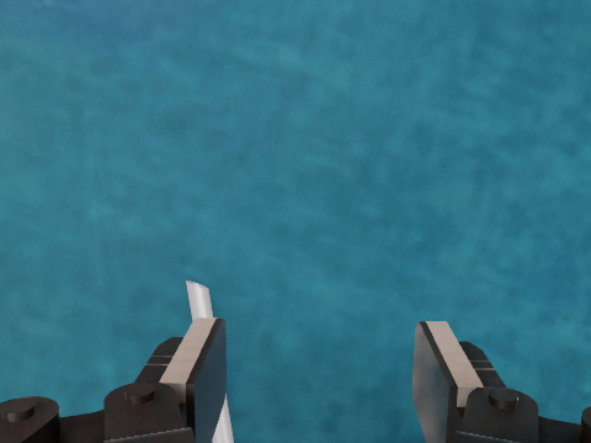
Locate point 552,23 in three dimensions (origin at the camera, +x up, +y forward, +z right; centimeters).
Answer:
(10.3, 32.4, 13.3)

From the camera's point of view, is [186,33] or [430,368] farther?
[186,33]

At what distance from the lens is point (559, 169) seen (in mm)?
324

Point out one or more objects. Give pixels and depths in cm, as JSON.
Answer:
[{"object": "straw", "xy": [200, 297], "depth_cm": 32.4}]

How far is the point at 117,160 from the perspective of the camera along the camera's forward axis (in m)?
0.337

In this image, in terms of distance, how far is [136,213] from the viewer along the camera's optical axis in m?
0.337

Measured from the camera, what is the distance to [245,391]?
13.14 inches

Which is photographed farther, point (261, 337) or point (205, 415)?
point (261, 337)

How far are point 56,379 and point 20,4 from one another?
0.647ft

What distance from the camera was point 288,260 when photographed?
1.090ft

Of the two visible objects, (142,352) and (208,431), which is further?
(142,352)

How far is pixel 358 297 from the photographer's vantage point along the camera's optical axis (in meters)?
0.330

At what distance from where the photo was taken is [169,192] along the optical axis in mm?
336

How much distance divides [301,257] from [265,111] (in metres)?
0.079

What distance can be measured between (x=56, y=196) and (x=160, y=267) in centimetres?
6.6

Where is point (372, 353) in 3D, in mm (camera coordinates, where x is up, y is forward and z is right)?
(-69, 330, 40)

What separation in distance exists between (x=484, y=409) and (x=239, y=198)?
23.8 cm

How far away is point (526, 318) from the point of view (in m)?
0.325
